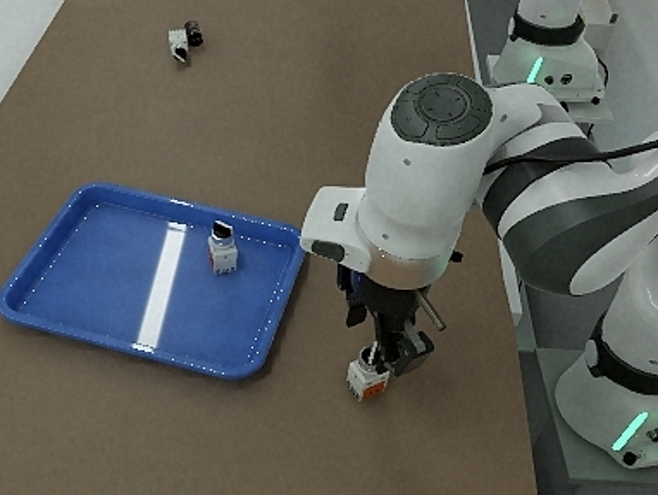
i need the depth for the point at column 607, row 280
590 mm
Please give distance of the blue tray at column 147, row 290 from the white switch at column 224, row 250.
110 mm
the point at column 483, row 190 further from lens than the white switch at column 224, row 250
No
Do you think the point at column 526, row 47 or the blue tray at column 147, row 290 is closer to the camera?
The blue tray at column 147, row 290
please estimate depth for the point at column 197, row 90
1308 mm
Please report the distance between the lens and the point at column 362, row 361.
851 mm
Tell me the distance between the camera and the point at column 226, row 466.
805 mm
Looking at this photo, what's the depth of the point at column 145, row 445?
812 mm
